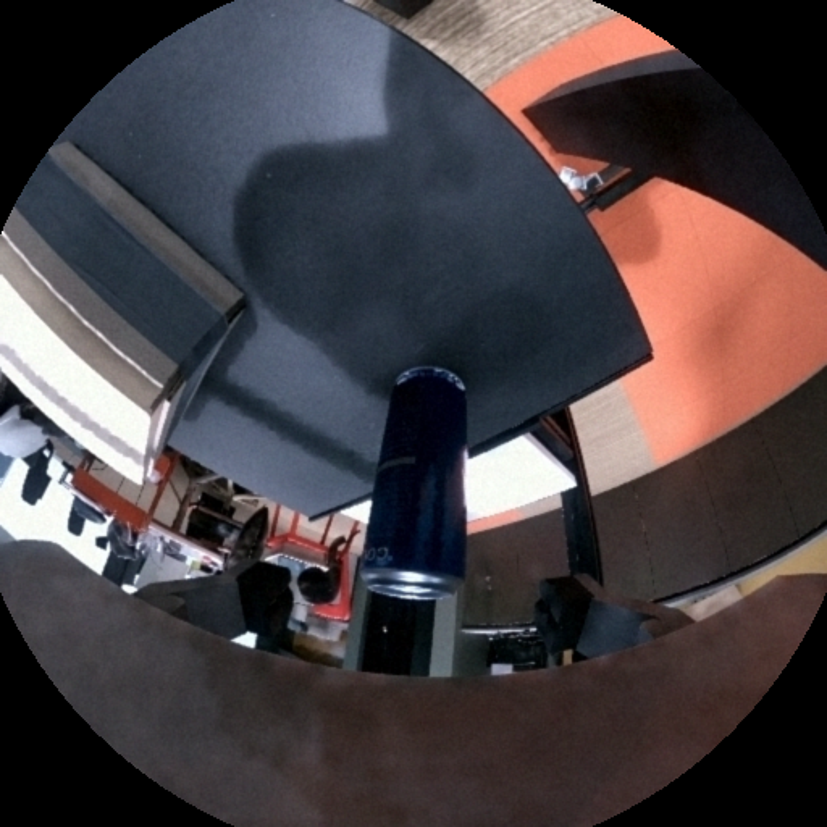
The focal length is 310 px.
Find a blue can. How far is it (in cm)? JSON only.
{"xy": [423, 519], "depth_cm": 13.3}
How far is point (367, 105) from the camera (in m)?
0.086
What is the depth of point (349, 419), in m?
0.251
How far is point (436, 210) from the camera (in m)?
0.125
